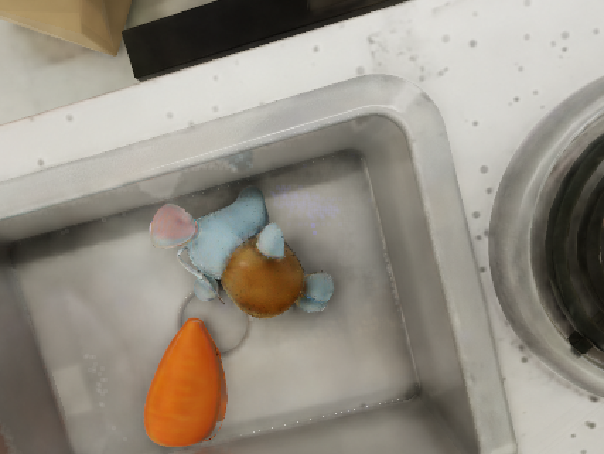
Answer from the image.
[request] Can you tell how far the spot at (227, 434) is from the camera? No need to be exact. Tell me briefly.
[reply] 0.27 m from the camera.
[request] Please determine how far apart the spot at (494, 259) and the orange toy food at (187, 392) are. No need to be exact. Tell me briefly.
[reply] It comes to 0.17 m.
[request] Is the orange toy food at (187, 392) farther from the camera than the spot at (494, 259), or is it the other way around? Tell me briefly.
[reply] That's the orange toy food at (187, 392).
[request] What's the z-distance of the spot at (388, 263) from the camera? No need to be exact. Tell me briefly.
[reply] It's about 0.27 m away.
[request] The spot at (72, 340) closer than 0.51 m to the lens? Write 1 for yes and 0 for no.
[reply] 1
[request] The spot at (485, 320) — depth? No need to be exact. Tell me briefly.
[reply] 0.20 m from the camera.
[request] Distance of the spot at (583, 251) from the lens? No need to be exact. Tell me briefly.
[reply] The spot at (583, 251) sits about 0.18 m away.
